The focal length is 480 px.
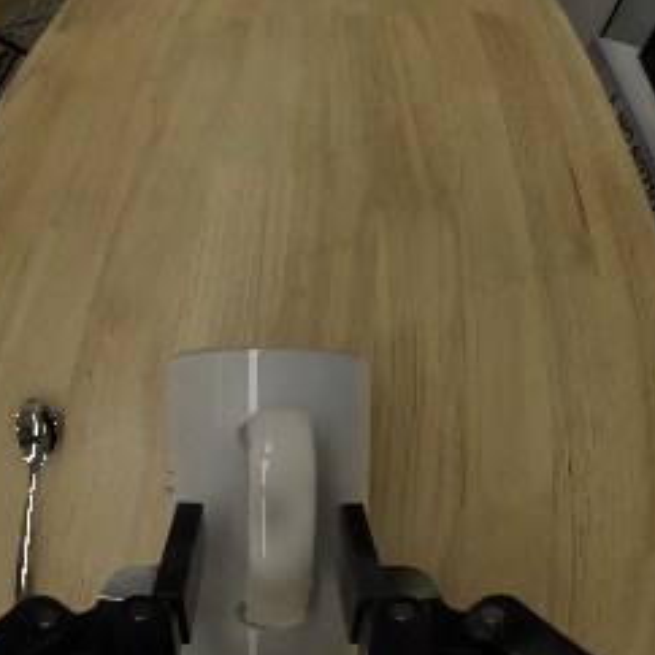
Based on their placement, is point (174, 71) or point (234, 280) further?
point (174, 71)

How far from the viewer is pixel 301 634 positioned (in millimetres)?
142

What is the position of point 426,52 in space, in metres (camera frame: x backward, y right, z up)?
(-0.337, 0.086, 0.215)

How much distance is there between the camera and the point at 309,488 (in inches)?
4.57

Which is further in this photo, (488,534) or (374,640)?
(488,534)

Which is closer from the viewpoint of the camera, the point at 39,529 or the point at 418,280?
the point at 39,529

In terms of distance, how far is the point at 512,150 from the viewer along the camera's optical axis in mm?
310

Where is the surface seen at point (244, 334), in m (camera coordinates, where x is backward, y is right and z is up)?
(-0.247, -0.042, -0.004)

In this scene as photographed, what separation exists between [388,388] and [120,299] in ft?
0.49

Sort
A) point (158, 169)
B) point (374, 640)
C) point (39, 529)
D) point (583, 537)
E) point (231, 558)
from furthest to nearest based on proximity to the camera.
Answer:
point (158, 169)
point (583, 537)
point (39, 529)
point (231, 558)
point (374, 640)

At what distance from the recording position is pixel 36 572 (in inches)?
7.57

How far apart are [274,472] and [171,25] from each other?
0.36 metres

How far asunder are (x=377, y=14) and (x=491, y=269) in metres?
0.25

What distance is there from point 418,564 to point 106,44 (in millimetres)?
416

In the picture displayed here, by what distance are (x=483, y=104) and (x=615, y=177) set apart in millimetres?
121

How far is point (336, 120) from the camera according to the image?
0.30 m

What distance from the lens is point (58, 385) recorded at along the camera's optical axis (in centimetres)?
22.5

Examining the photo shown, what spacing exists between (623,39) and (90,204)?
1.27m

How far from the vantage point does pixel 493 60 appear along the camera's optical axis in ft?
1.13

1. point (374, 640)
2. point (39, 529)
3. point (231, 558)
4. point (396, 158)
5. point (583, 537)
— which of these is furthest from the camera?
point (396, 158)

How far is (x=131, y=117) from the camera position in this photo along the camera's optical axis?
0.934ft

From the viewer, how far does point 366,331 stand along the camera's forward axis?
10.05 inches

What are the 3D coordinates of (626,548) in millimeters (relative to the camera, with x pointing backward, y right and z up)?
(-227, 171, -139)
